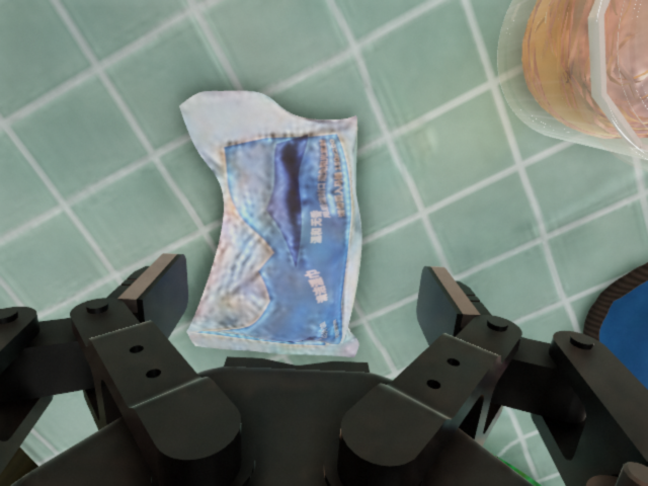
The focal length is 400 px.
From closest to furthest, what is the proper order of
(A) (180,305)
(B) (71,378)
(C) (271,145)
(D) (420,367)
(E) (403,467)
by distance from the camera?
1. (E) (403,467)
2. (D) (420,367)
3. (B) (71,378)
4. (A) (180,305)
5. (C) (271,145)

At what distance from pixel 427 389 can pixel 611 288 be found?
17.8cm

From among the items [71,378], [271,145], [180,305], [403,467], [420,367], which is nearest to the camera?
[403,467]

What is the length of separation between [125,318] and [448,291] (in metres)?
0.090

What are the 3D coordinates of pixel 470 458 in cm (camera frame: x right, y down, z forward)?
(2.4, 3.5, 6.5)

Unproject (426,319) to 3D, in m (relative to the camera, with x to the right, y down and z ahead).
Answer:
(0.035, 0.026, 0.138)

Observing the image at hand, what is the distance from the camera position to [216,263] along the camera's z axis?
177mm

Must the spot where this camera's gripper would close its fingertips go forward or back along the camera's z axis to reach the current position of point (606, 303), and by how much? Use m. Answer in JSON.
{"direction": "forward", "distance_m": 0.046}

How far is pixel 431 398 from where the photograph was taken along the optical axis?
2.72 inches

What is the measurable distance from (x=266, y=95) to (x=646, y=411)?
15.1cm

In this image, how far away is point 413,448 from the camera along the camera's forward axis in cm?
5.6

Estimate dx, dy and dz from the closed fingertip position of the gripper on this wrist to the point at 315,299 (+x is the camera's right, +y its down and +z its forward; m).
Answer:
(0.004, 0.011, 0.019)

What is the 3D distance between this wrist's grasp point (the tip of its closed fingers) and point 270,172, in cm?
4.6

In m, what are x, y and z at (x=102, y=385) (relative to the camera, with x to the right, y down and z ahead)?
(-0.044, 0.028, 0.080)

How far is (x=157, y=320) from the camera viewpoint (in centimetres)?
11.9

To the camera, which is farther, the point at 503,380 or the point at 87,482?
the point at 503,380

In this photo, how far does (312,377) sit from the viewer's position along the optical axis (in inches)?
3.22

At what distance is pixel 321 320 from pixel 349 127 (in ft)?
0.272

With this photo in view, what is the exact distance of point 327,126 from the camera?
0.161 m

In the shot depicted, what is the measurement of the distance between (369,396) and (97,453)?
0.141 ft

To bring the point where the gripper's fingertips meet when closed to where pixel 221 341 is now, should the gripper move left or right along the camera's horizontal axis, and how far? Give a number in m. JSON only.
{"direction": "left", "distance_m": 0.045}

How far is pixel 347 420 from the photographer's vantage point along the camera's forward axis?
6.0 cm

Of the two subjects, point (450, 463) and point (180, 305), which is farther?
point (180, 305)

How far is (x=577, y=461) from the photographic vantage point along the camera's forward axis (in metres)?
0.084

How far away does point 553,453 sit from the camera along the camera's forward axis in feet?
0.309

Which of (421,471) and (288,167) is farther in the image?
(288,167)

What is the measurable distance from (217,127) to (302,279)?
0.234 feet
